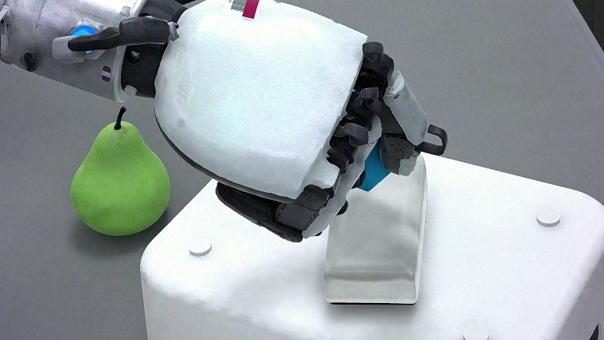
Operator: What's the depth to pixel (598, 9)? I need it in cm. Roughly is fine.
Robot: 171 centimeters
Operator: Quick one: depth of the green pear at (138, 185)? I need it in cm. Roughly is fine.
Robot: 85 centimeters
Operator: Relative to the camera, is pixel (114, 182) farther off than pixel (95, 35)?
Robot: yes
Operator: Distance from the green pear at (138, 185) to pixel (346, 12)? I need it in cm. Roughly is fine.
Robot: 35 centimeters
Operator: Do you think pixel (330, 11) or pixel (532, 107) is closer to the camera?
Robot: pixel (532, 107)
Operator: Is the camera more than 50 centimeters away from pixel (119, 265)?
Robot: yes
Operator: Depth of pixel (346, 12) from the viewer? I need it in cm. Roughly is fine.
Robot: 112 centimeters
